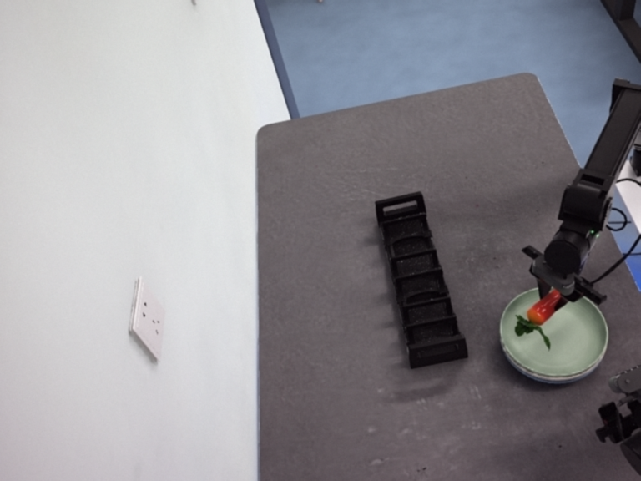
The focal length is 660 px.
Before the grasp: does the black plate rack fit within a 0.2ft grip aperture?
No
